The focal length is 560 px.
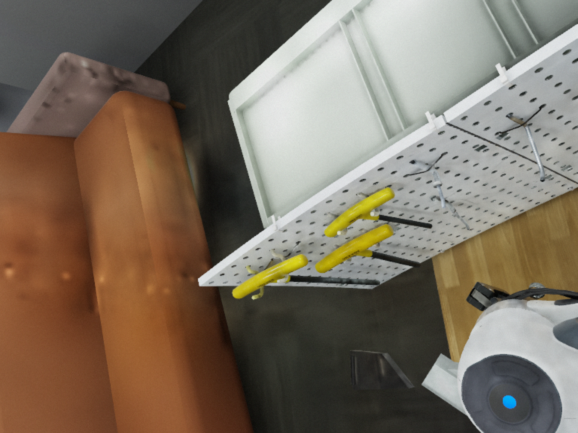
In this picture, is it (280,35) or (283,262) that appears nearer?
(283,262)

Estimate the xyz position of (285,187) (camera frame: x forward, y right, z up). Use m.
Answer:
(0.705, -0.004, 0.036)

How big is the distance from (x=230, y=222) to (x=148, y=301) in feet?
1.857

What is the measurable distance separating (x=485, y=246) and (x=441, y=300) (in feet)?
0.395

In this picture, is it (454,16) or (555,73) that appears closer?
(555,73)

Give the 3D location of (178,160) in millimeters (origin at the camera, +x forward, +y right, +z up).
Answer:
(2472, -487, 247)

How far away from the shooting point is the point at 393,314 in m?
1.877

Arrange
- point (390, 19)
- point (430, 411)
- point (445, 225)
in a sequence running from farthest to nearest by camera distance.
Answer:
point (430, 411) → point (445, 225) → point (390, 19)

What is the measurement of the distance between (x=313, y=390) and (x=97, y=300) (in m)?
0.986

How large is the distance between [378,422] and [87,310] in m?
1.256

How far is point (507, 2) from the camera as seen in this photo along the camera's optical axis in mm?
525

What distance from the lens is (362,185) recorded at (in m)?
0.621

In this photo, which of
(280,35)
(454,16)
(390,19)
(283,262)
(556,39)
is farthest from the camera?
(280,35)

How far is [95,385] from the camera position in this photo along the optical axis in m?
2.197

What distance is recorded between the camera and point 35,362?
2119mm

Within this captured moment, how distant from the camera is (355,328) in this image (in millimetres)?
1980

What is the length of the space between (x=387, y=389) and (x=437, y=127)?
149.7 cm

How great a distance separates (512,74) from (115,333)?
2048mm

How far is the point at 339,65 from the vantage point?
0.663 meters

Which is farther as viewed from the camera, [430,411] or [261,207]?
[430,411]

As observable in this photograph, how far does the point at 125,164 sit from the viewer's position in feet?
7.611

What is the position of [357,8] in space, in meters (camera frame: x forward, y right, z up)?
(0.643, 0.078, 0.239)

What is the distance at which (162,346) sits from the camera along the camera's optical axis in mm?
2020
